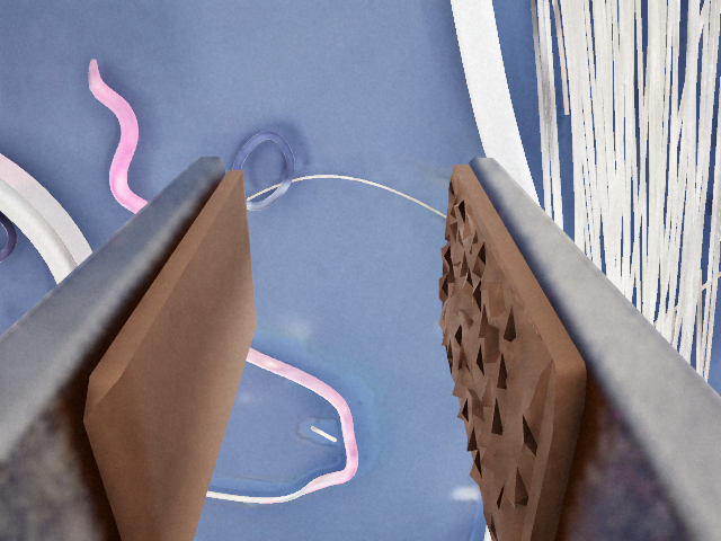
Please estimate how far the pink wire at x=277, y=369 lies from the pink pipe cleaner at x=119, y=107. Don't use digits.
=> eighty-five millimetres
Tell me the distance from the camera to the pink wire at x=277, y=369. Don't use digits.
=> one hundred eighty-two millimetres
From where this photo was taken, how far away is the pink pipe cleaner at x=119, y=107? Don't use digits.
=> one hundred forty-seven millimetres
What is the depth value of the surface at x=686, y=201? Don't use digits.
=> one hundred sixty millimetres
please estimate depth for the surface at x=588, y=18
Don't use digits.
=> one hundred forty-one millimetres
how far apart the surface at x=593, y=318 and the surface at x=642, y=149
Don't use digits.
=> one hundred twenty-six millimetres
